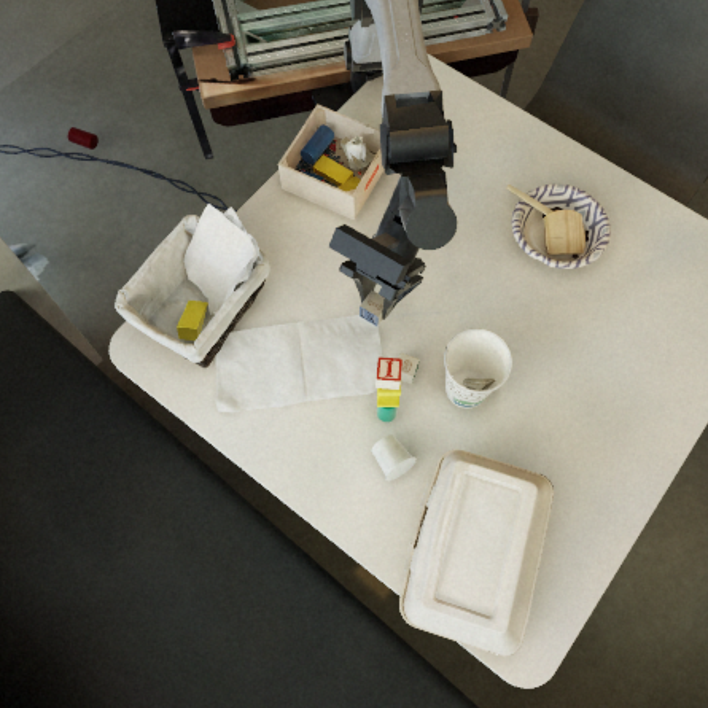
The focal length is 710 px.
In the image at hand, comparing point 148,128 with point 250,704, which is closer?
point 250,704

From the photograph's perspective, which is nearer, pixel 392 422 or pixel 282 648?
pixel 392 422

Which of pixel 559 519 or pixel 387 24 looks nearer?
pixel 387 24

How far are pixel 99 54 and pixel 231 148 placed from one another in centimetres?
54.4

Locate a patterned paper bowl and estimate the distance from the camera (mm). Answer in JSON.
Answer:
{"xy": [527, 228], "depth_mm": 1118}

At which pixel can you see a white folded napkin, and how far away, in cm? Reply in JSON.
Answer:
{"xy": [268, 373], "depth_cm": 102.8}

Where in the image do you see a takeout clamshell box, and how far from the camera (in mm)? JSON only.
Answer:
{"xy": [451, 575], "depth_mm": 851}

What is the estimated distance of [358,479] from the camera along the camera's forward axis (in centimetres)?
97.1

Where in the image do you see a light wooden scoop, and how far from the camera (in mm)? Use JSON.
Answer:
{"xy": [570, 236], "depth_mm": 1091}

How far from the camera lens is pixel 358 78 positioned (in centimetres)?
123.8

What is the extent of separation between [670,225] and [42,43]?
1.96 metres

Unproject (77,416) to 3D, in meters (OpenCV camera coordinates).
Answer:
(-0.490, 0.110, 1.275)

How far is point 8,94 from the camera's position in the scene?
213.2cm

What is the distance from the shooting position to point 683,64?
138.3 centimetres

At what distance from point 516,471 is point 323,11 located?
88.2 cm

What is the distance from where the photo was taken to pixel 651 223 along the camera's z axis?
112.3 centimetres

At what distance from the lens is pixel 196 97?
6.994 ft

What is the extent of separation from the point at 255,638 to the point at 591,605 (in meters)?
0.53

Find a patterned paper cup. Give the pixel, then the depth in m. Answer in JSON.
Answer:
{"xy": [494, 360], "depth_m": 0.967}

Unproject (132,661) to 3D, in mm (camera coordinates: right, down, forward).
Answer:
(-344, 478, 1117)

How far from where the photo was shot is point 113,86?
2146mm

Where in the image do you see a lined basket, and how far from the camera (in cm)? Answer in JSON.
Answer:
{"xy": [158, 277], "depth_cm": 102.7}

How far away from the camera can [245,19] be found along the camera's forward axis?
1.27m
